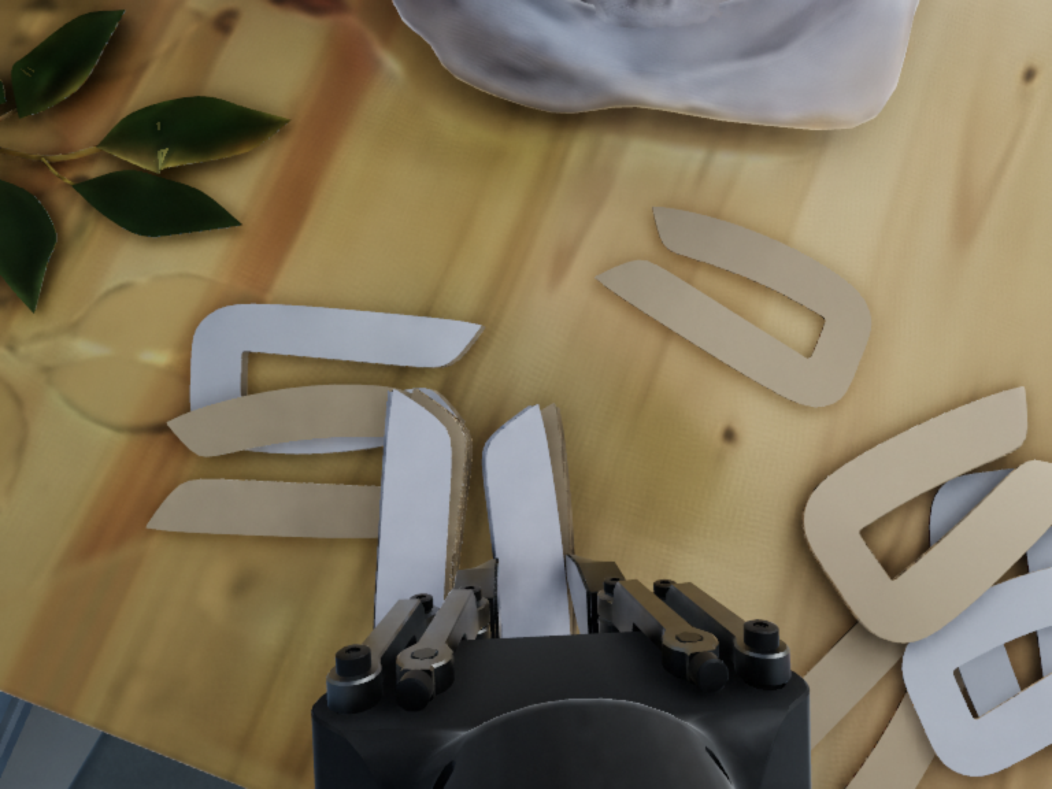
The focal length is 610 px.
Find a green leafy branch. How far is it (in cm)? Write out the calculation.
Position in the image: (155, 196)
Endpoints: (141, 108), (159, 236)
Span in the image = √((159 - 141)² + (236 - 108)²) = 129 px
Actual span ≈ 5.9 cm
Distance from the camera = focal length · actual span / span in the image = 610 · 5.9 / 129 = 27.9 cm
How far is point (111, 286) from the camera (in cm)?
27.1
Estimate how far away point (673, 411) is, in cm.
27.4
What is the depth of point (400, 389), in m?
0.263
